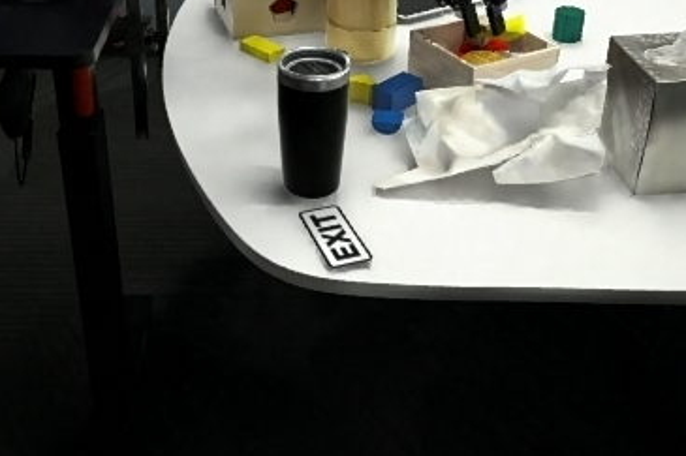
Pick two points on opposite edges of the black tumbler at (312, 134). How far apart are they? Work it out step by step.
True size ≈ 6.5 cm
Endpoints: (280, 134), (345, 134)
Size in the image = 345 - 280 = 65 px
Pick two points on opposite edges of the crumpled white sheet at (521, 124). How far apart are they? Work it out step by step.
True size ≈ 20.0 cm
Endpoints: (404, 129), (601, 121)
Size in the image = sqrt((601 - 404)^2 + (129 - 121)^2) = 197 px
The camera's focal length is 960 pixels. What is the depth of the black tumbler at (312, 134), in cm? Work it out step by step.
Depth = focal length * true size / size in the image = 960 * 6.5 / 65 = 96.0 cm
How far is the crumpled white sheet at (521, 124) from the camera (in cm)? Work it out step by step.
Depth = focal length * true size / size in the image = 960 * 20.0 / 197 = 97.5 cm
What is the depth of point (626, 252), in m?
0.893
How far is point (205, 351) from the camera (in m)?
1.860
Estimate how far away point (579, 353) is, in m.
1.842
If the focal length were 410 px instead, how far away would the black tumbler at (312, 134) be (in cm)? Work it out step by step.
Depth = focal length * true size / size in the image = 410 * 6.5 / 65 = 41.0 cm
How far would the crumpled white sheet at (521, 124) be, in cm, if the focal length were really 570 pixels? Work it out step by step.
Depth = focal length * true size / size in the image = 570 * 20.0 / 197 = 57.9 cm
